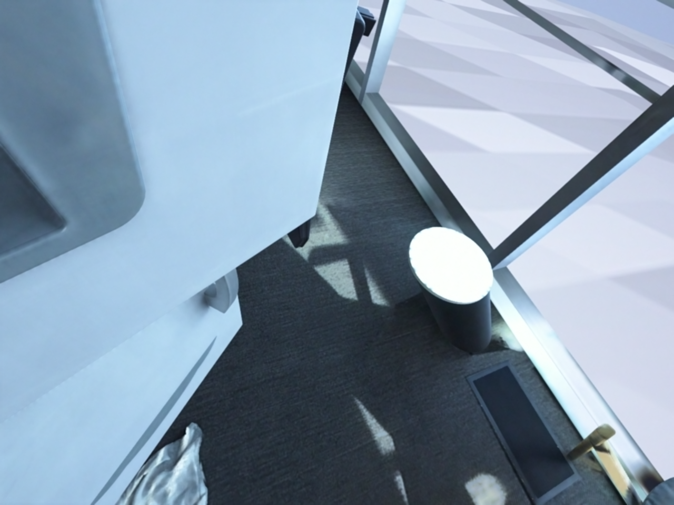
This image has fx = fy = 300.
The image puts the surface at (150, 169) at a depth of three inches.
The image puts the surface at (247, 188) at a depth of four inches.
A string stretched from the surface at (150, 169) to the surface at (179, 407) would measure fourteen inches.
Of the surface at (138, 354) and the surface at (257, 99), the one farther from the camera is the surface at (138, 354).
